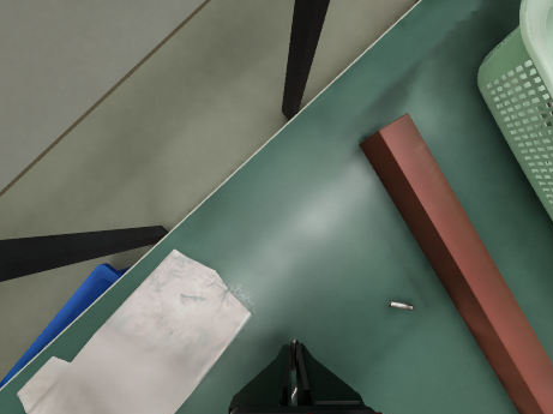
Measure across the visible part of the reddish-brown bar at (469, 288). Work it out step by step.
True size ≈ 4.6 cm
Edge pixels: (451, 299), (500, 271)
Apparent size = sqrt((500 - 451)^2 + (299 - 271)^2) = 56 px
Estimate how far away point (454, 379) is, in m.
0.233
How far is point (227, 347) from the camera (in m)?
0.219
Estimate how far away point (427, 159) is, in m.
0.193
